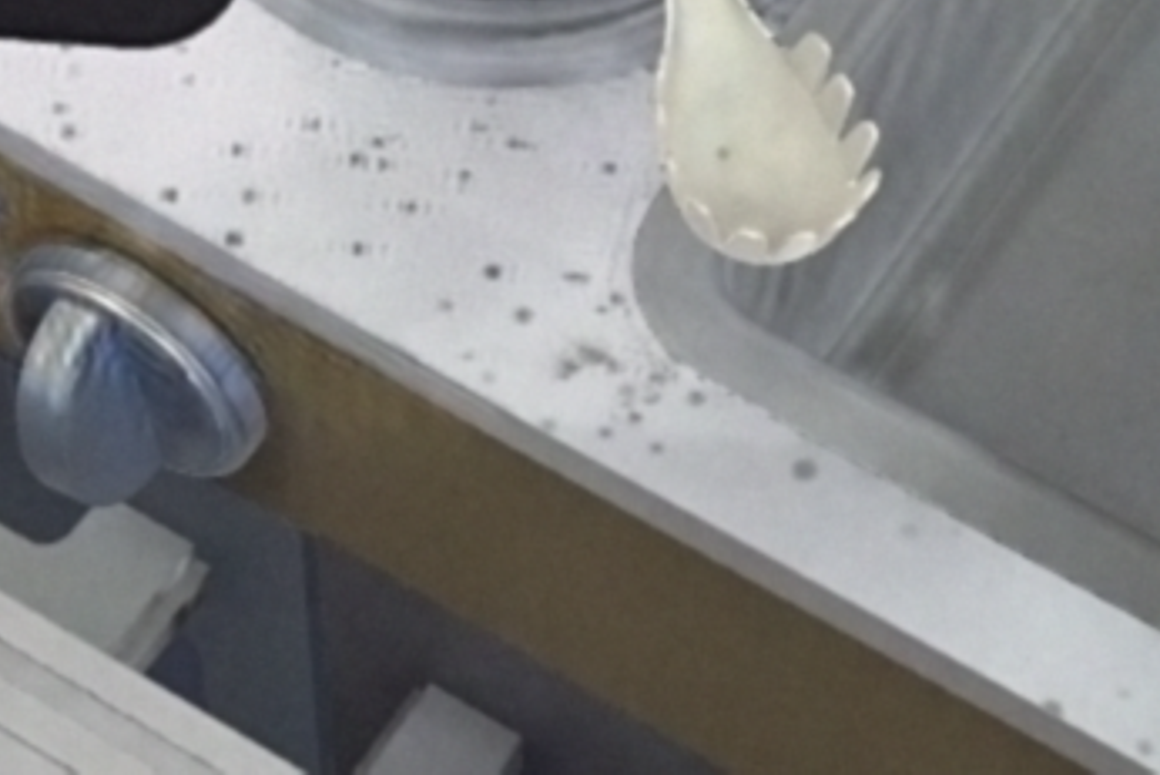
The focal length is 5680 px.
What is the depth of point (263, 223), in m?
1.005
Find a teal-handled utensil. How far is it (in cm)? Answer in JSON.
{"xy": [712, 78], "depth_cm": 93.8}
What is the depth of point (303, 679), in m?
1.138
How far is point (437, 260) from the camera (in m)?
1.001
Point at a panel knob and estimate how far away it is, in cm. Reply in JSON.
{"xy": [85, 370], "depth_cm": 103.6}
